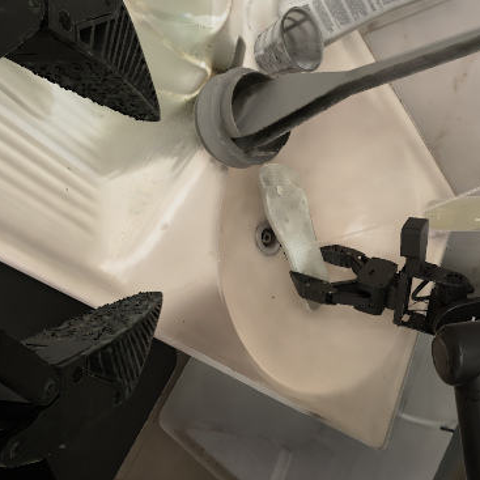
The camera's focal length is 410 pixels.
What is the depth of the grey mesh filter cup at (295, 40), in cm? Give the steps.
Physical size ≈ 7.9 cm
Edges: (253, 46), (323, 37)
Apparent size = √((323 − 253)² + (46 − 37)²) = 71 px
Depth = focal length × physical size / apparent size = 410 × 7.9 / 71 = 45.6 cm
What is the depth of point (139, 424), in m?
1.00
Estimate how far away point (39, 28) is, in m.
0.10
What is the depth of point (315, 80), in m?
0.35
